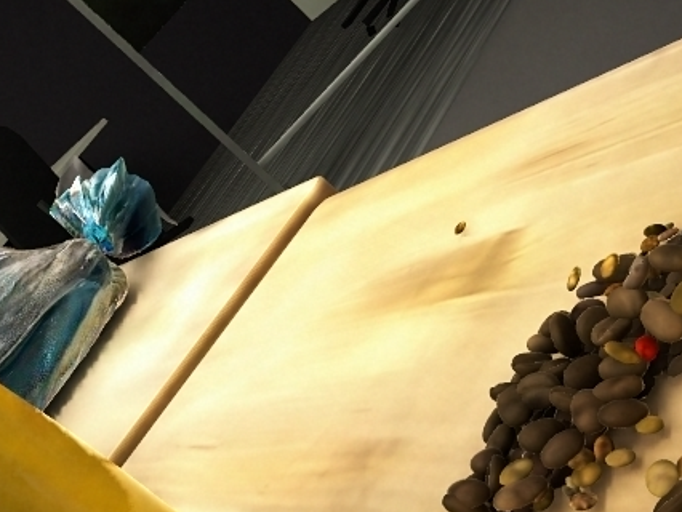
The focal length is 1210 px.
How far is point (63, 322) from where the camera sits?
0.73m

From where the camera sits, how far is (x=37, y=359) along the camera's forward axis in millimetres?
706

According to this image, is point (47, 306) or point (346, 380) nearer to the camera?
point (346, 380)

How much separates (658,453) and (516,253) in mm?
128

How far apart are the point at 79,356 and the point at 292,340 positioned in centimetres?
30.9

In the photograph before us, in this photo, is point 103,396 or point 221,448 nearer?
point 221,448

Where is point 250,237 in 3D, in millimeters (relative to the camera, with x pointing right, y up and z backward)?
(-48, 10, -639)

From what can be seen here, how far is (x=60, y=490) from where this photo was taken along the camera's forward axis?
250mm

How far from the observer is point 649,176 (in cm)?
31.7

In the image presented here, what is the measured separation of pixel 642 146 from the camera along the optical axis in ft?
1.10

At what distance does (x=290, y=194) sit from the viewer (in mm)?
639

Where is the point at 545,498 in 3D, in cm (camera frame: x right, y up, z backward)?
(4.0, -4.7, -23.8)

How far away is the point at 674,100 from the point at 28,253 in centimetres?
52.1

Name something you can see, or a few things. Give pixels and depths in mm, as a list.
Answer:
- spilt beans (669,253): 243 mm

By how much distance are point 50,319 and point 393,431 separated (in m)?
0.44

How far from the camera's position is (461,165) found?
0.45 metres

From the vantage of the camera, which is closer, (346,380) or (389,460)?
(389,460)

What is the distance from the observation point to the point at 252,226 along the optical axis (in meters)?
0.66
